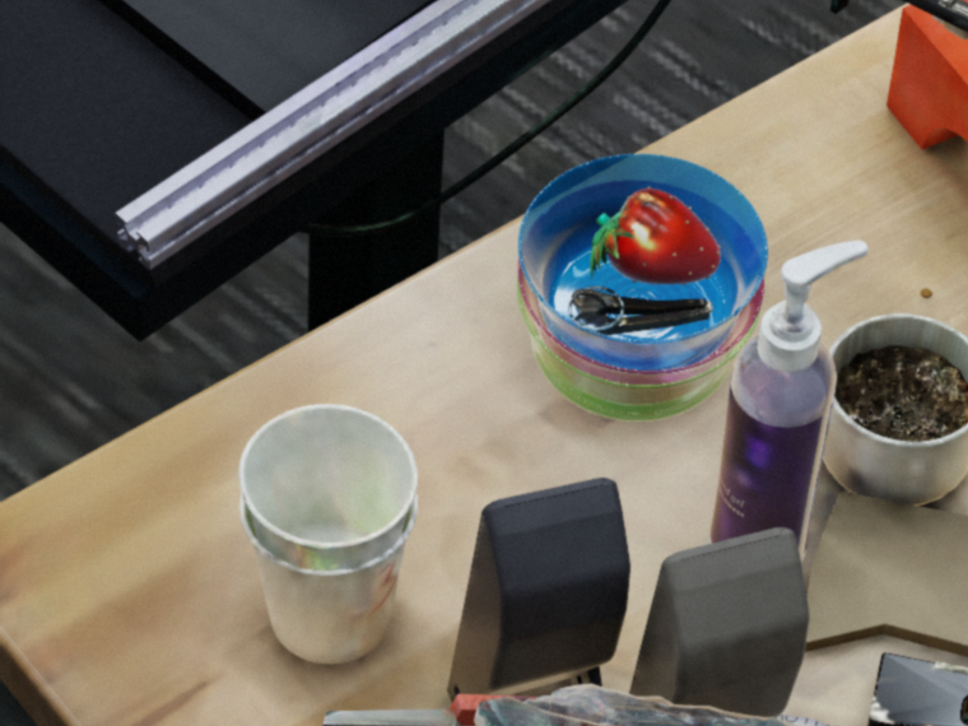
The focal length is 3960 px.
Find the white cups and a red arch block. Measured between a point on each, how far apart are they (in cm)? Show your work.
White cups: at (331, 484), depth ≈ 181.9 cm
Red arch block: at (958, 93), depth ≈ 198.7 cm
Offset across the image ≈ 35.7 cm
Depth offset = 198.7 − 181.9 = 16.8 cm
Total distance = √(offset across the image² + depth offset²) = √(35.7² + 16.8²) = 39.5 cm
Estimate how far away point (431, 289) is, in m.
1.970
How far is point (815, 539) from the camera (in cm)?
189.1
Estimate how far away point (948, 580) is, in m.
1.868
